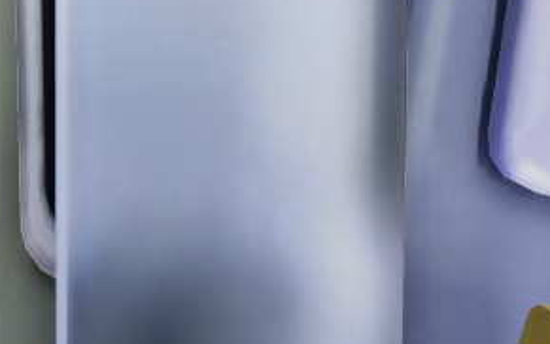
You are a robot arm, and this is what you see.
### Estimate the camera's range to point [516, 4]. Roughly is fine.
12 cm

### Estimate the camera's range to point [6, 163]. Roughly is fine.
14 cm

### Estimate the camera's range to point [127, 203]. Roughly is fine.
12 cm

